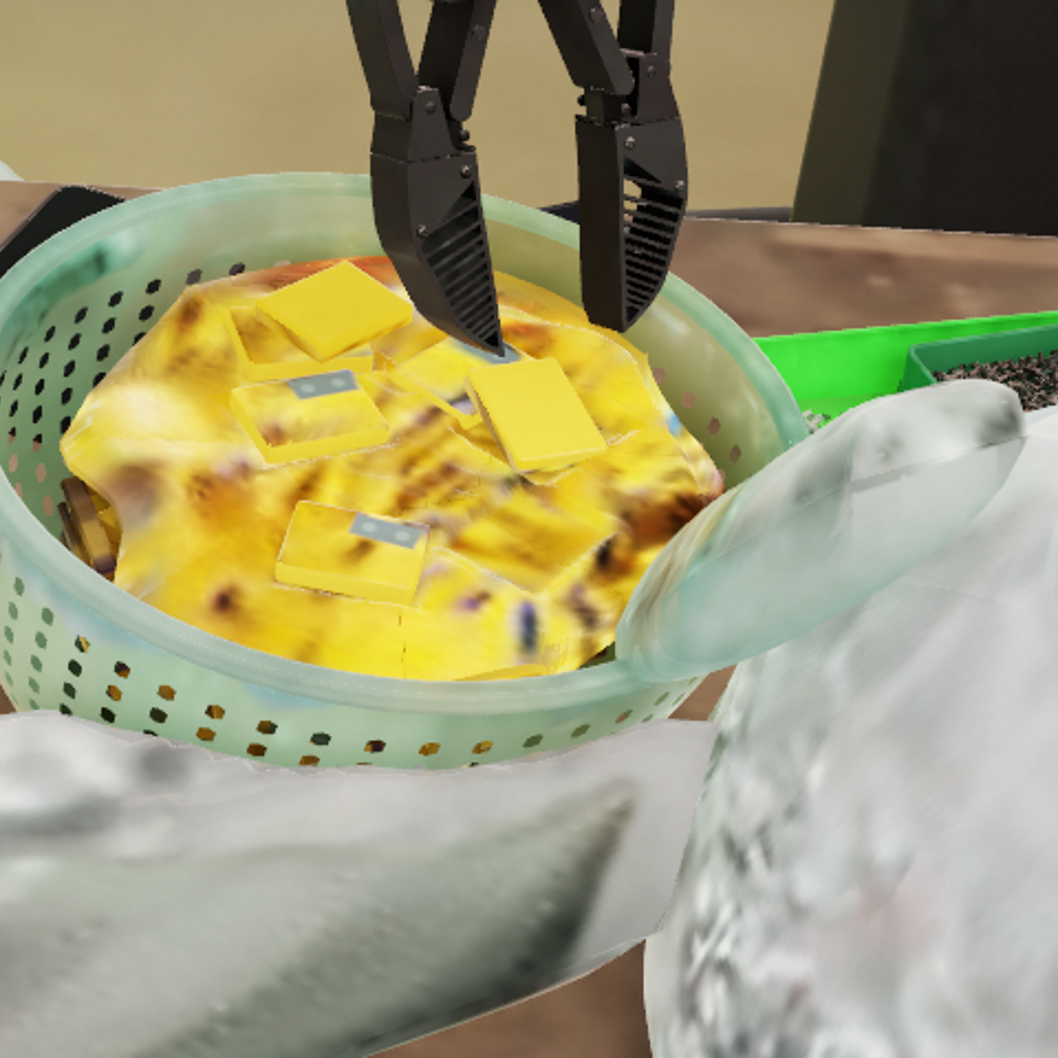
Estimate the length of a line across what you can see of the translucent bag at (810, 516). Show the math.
True size ≈ 4.4 cm
Endpoints: (773, 460), (866, 598)
Size in the image = √((866 − 773)² + (598 − 460)²) = 166 px
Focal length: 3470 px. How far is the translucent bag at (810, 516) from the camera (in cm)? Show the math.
Depth = focal length × true size ÷ size in the image = 3470 × 4.4 ÷ 166 = 92.0 cm
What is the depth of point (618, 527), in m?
1.024
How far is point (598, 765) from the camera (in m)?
0.954
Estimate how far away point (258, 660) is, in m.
0.937
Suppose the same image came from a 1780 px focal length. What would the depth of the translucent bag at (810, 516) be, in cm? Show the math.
Depth = focal length × true size ÷ size in the image = 1780 × 4.4 ÷ 166 = 47.2 cm
